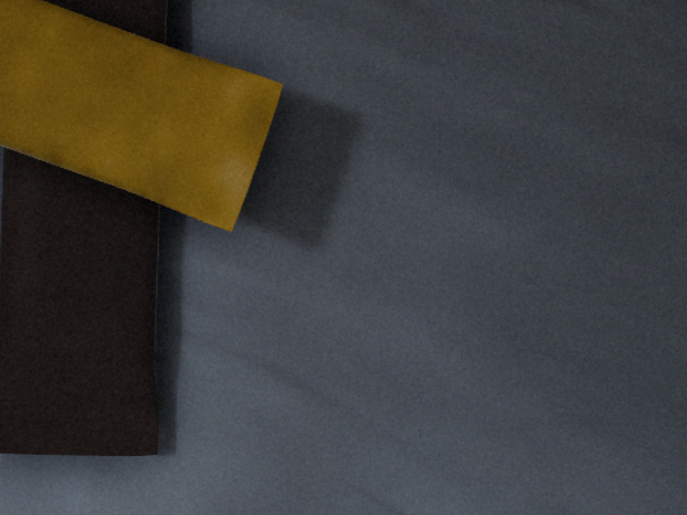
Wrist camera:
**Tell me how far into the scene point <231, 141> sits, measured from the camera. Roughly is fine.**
0.18 metres

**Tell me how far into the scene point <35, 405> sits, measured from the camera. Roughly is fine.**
0.19 metres

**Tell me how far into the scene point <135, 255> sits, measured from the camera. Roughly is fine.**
0.19 metres

